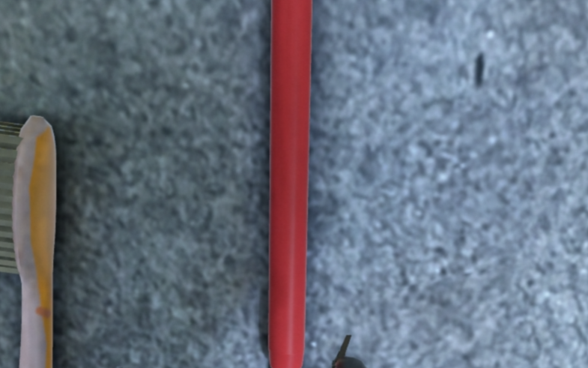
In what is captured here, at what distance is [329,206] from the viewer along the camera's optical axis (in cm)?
12.7

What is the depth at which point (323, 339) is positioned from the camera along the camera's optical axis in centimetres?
13.2

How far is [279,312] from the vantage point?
0.407 feet

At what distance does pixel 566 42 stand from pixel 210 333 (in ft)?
0.263

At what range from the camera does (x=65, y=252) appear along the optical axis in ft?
0.418

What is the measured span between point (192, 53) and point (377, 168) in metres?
0.037

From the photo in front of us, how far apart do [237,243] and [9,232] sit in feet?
0.128

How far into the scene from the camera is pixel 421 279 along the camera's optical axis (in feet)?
0.425

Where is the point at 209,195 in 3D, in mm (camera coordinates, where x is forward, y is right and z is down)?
(126, -15, 2)

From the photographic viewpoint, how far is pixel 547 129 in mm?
125

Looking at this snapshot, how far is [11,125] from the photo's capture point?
11.6 cm

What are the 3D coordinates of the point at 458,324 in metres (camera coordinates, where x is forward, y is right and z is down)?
(0.132, 0.030, 0.026)

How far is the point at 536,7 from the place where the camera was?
0.395ft
